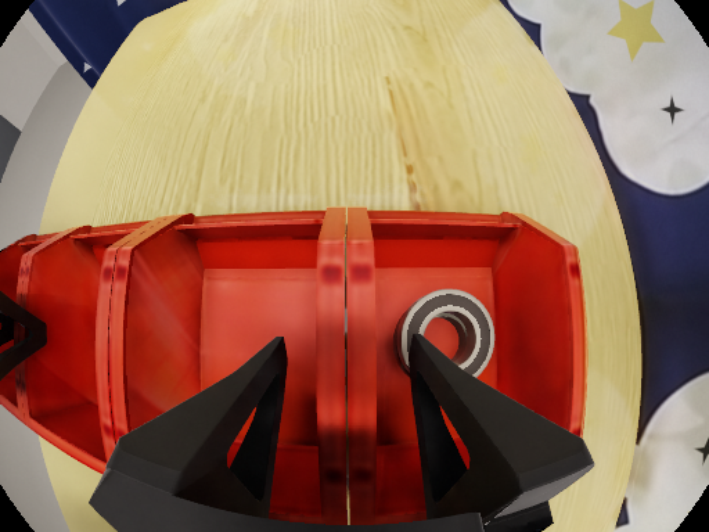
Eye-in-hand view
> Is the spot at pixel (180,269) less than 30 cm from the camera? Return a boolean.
True
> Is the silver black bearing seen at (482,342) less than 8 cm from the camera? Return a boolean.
False
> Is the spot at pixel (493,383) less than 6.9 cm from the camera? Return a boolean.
False
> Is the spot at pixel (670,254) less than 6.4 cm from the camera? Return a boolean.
False
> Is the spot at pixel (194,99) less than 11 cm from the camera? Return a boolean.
False
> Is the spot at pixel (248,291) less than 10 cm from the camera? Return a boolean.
False
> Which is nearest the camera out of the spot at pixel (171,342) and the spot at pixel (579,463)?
I'd say the spot at pixel (579,463).
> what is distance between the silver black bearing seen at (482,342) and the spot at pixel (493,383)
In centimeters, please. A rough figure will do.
About 4 cm, straight-line.
